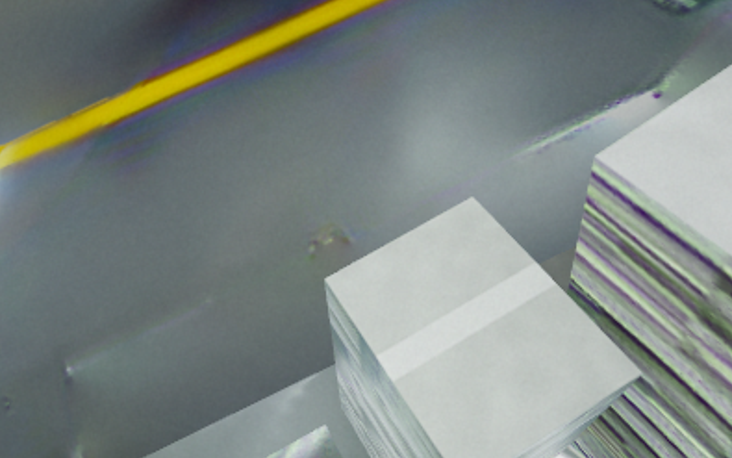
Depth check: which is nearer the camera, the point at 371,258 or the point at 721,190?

point at 721,190

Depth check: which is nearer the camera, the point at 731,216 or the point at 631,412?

point at 731,216

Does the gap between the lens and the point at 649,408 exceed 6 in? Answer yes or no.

Yes

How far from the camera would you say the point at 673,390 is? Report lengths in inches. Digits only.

9.8

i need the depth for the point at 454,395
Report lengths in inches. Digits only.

9.3

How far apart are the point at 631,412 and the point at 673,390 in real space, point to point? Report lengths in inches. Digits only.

1.6

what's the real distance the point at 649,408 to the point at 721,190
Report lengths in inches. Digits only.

4.3

